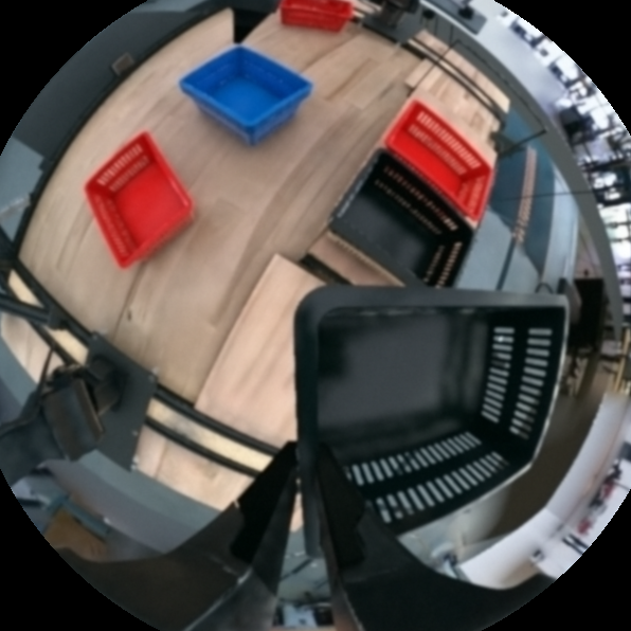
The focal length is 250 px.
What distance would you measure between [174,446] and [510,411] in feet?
1.35

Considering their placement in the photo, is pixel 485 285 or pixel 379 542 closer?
pixel 379 542

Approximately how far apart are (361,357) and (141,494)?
1836 mm

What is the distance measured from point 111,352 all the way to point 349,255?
34.8 cm

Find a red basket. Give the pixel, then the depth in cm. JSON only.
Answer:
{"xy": [404, 142], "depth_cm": 28.1}

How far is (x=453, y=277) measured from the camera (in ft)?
0.80

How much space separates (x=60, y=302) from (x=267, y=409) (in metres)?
0.39

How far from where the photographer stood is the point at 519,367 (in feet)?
0.39

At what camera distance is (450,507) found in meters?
0.09

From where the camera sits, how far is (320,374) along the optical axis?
12.3cm

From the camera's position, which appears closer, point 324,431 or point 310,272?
point 324,431

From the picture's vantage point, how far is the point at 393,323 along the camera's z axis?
0.422 ft

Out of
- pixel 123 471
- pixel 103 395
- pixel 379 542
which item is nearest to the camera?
pixel 379 542

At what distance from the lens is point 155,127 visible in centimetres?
25.2

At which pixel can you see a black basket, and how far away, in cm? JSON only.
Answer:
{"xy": [373, 394], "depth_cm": 13.0}

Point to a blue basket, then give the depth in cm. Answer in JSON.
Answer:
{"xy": [239, 98], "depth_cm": 25.7}

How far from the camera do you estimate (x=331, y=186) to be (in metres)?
0.32

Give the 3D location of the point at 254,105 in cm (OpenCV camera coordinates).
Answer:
(-9.3, -31.1, 26.3)

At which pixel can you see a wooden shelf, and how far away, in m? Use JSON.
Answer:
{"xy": [324, 249], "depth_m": 0.280}

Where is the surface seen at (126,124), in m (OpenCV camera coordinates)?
(-0.325, -0.323, 0.238)

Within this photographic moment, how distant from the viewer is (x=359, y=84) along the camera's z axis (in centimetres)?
30.3
